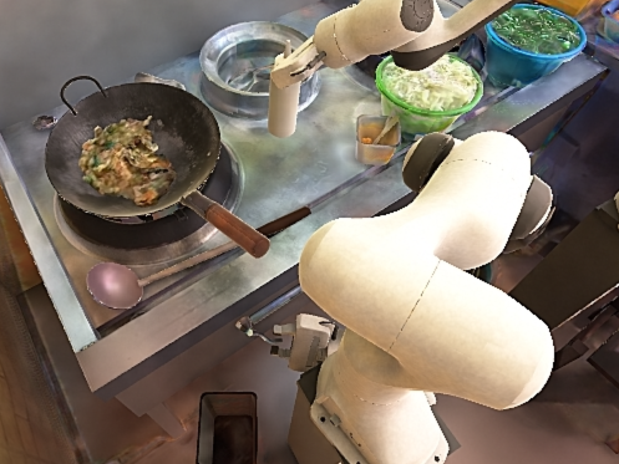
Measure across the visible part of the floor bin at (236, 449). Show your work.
True size ≈ 16.0 cm
Edges: (198, 431), (257, 431)
Size in the image = 257 - 198 = 59 px
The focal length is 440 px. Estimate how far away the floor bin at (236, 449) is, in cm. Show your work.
Distance from the camera = focal length × true size / size in the image = 440 × 16.0 / 59 = 119.3 cm
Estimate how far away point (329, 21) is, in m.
0.731
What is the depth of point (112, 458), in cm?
131.9
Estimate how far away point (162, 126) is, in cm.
102.2
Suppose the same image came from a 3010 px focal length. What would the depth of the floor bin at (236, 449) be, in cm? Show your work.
Distance from the camera = focal length × true size / size in the image = 3010 × 16.0 / 59 = 816.3 cm
